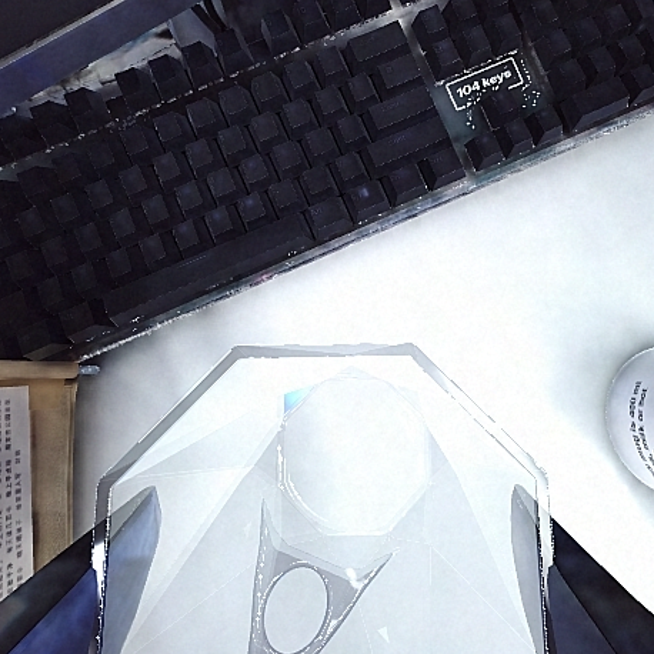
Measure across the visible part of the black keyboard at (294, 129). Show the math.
Actual size ≈ 13.1 cm
Edges: (258, 40), (343, 248)
Size in the image = sqrt((343 - 258)^2 + (248 - 40)^2) = 225 px
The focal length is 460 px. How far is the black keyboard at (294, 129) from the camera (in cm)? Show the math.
Distance = focal length * actual size / size in the image = 460 * 13.1 / 225 = 26.8 cm
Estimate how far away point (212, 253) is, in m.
0.249
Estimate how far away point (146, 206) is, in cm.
25.0
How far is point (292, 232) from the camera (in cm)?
25.1
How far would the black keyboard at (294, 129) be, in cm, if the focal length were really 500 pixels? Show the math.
Distance = focal length * actual size / size in the image = 500 * 13.1 / 225 = 29.1 cm
